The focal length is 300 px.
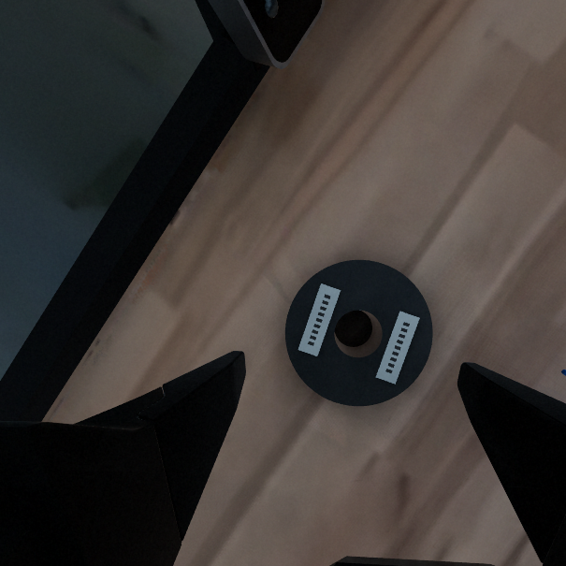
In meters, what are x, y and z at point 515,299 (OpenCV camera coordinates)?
(0.139, 0.012, 0.156)

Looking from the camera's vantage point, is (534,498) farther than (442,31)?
No

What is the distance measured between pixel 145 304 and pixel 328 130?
0.15 metres

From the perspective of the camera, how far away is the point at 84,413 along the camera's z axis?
199 mm

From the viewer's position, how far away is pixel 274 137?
191 millimetres

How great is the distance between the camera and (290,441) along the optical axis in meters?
0.17

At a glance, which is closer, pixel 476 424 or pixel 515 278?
pixel 476 424

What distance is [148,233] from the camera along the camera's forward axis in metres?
0.19

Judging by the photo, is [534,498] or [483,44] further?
[483,44]

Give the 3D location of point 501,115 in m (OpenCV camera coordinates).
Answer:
(0.129, -0.093, 0.167)

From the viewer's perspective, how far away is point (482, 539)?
145mm

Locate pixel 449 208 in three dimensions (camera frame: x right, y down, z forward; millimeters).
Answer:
(100, -41, 168)

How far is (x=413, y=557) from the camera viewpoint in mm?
152

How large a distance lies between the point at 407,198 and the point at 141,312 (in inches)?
6.92

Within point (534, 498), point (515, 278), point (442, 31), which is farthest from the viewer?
point (442, 31)

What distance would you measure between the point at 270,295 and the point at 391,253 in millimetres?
77

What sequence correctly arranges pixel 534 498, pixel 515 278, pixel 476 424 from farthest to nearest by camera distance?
pixel 515 278, pixel 476 424, pixel 534 498

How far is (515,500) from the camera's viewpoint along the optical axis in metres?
0.06

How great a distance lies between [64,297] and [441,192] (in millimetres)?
222

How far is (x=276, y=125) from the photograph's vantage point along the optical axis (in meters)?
0.19

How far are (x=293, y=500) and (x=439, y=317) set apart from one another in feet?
0.48

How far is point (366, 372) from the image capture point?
0.439 feet

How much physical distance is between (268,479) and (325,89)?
0.782 feet
